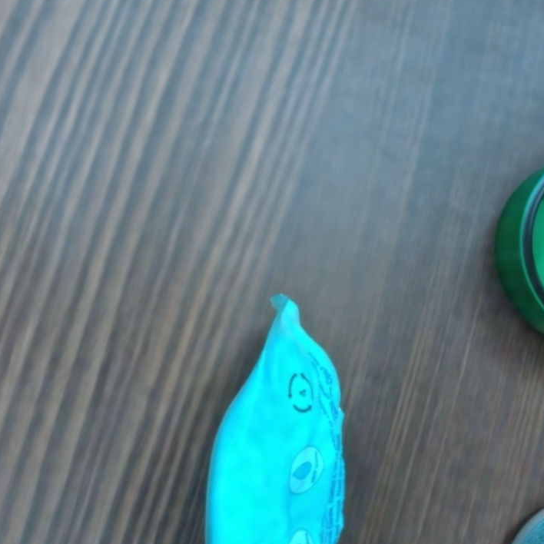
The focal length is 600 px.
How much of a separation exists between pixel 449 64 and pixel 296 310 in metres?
0.11

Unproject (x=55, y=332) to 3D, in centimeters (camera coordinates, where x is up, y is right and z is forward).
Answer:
(-2.1, -7.5, 21.0)

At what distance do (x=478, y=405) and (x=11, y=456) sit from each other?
0.16 m

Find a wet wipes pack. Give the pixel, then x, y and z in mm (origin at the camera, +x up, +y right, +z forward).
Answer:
(284, 446), at (-35, 3, 122)

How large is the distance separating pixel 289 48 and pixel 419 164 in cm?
6.2

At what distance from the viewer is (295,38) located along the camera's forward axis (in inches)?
8.45

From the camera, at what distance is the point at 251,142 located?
21.3 cm

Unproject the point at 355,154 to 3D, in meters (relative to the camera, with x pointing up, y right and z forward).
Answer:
(0.042, 0.030, 0.212)

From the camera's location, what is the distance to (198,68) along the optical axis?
0.21m

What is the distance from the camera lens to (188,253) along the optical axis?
211 millimetres

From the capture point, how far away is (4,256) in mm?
212

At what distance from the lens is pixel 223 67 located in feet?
0.70

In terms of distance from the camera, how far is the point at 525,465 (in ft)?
0.68

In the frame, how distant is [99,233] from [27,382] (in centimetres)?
5.6

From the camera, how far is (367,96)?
0.21m
